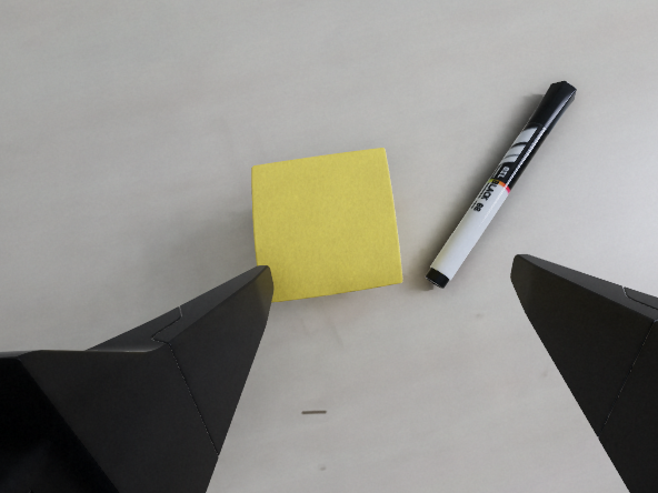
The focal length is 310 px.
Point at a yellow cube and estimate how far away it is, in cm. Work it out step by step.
Pixel: (327, 232)
Edge pixels: (253, 235), (395, 215)
Size in pixels = sqrt((395 - 253)**2 + (235 - 215)**2) = 143 px
Actual size ~ 6.1 cm
Distance from the camera = focal length * actual size / size in pixels = 310 * 6.1 / 143 = 13.2 cm
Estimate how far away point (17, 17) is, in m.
0.196
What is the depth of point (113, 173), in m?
0.192
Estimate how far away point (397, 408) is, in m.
0.188
